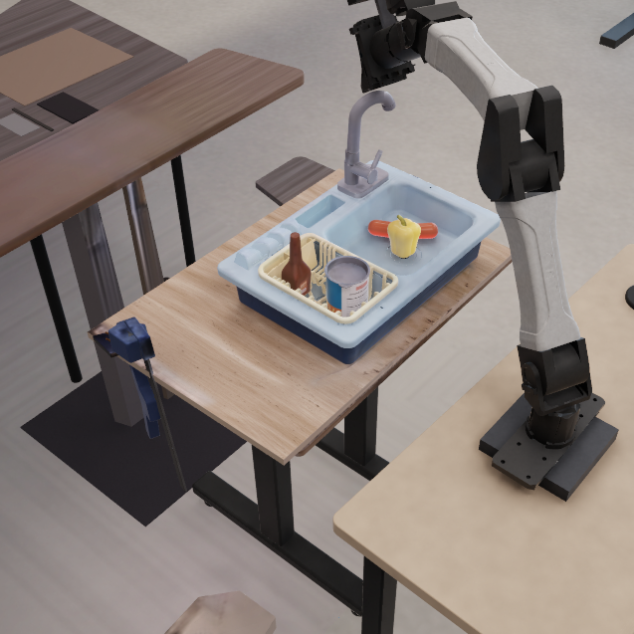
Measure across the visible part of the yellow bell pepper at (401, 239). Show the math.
Physical size ≈ 6.2 cm
Endpoints: (397, 255), (407, 219)
Size in pixels = √((407 − 397)² + (255 − 219)²) = 37 px
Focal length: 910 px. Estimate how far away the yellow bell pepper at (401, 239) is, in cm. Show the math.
Depth = focal length × physical size / size in pixels = 910 × 6.2 / 37 = 152.5 cm
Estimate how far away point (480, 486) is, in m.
1.227
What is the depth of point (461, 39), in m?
1.165
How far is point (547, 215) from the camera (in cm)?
113.0
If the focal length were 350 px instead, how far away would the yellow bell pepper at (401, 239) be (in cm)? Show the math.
Depth = focal length × physical size / size in pixels = 350 × 6.2 / 37 = 58.6 cm
